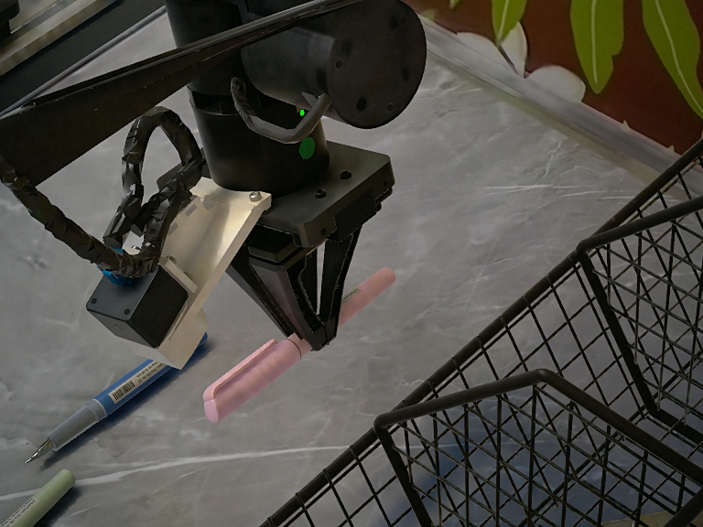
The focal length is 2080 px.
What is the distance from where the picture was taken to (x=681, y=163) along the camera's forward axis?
0.765 metres

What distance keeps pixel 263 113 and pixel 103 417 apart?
0.238 metres

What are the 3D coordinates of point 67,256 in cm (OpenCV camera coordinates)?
(-16.4, -0.4, 119.7)

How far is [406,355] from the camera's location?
3.732 ft

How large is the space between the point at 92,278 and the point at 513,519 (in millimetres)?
288

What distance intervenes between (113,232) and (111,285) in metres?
0.028

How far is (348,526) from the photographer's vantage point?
1056mm

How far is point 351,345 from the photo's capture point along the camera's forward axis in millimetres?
1144

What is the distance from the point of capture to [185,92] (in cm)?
129.7

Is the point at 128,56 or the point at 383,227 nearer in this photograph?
the point at 383,227

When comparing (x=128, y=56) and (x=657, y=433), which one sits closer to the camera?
(x=657, y=433)

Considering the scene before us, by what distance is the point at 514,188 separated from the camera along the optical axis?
4.032 ft

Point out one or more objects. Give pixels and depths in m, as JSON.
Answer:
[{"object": "blue pen", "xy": [134, 382], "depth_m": 1.113}, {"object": "pink pen cap", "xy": [254, 371], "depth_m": 1.009}, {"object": "black wire basket", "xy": [675, 463], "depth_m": 0.574}, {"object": "pale green pen", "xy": [41, 499], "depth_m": 1.058}]

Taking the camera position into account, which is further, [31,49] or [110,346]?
[31,49]

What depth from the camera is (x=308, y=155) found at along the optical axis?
966mm

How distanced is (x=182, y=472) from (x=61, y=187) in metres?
0.235

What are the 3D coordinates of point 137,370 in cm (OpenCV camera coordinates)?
(-11.5, 5.7, 111.8)

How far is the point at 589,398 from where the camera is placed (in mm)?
591
